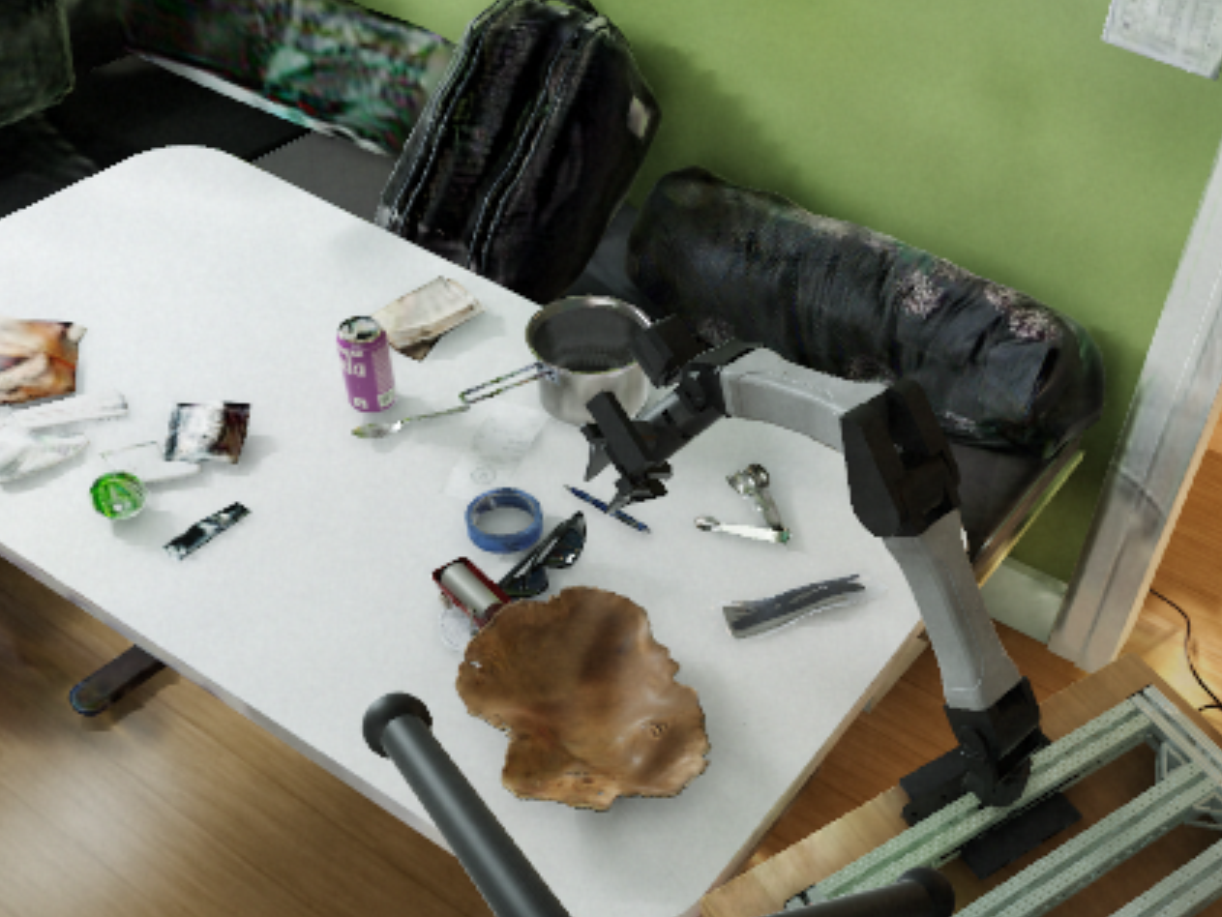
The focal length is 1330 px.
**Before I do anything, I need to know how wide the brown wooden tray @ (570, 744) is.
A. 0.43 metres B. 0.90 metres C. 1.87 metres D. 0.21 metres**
D. 0.21 metres

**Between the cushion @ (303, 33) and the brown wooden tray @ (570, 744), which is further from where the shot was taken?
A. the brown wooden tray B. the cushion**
B. the cushion

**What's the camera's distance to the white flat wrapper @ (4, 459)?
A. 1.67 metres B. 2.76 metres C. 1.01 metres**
A. 1.67 metres

